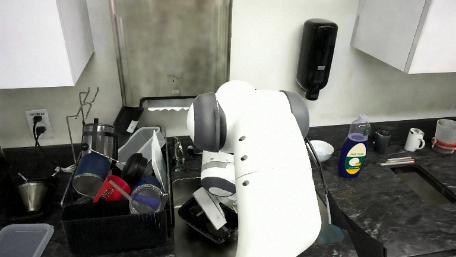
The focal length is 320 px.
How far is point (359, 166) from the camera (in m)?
1.24
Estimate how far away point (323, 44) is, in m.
1.11
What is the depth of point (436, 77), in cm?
142.1
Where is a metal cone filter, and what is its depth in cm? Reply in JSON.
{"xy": [38, 192], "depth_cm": 102.5}
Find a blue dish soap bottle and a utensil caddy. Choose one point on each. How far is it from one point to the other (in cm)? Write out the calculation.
Blue dish soap bottle: at (355, 155), depth ≈ 120.6 cm
Utensil caddy: at (103, 231), depth ≈ 84.1 cm
Offset in the image plane ≈ 82.0 cm
Depth offset = 120.6 - 84.1 = 36.5 cm
Straight-line distance = sqrt(offset in the image plane^2 + depth offset^2) = sqrt(82.0^2 + 36.5^2) = 89.8 cm
